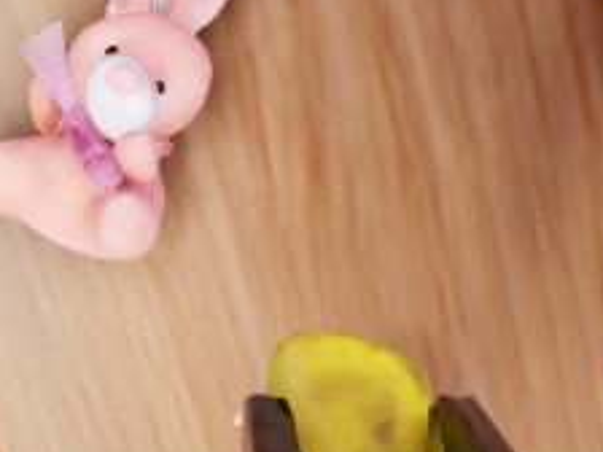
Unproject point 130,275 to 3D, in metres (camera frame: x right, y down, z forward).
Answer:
(-0.047, 0.014, 0.267)

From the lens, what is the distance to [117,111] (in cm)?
22.1

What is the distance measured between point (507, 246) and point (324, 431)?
0.133 m

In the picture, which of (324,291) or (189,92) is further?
(324,291)

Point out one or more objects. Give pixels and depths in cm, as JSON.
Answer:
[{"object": "pink plush toy", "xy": [114, 157], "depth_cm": 23.1}]

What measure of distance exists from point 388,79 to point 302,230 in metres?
0.045

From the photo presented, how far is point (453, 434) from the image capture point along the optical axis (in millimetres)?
159

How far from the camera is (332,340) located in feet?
0.527

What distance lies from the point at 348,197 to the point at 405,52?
4.0 cm

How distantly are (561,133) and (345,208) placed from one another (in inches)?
2.34

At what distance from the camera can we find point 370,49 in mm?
263

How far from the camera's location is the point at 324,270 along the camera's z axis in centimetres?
27.4

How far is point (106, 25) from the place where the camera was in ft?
0.758

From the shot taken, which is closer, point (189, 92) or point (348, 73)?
point (189, 92)

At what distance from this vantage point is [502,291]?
0.928 ft

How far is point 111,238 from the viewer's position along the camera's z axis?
0.717ft

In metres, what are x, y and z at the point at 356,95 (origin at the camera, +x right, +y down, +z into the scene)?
(0.014, -0.034, 0.265)
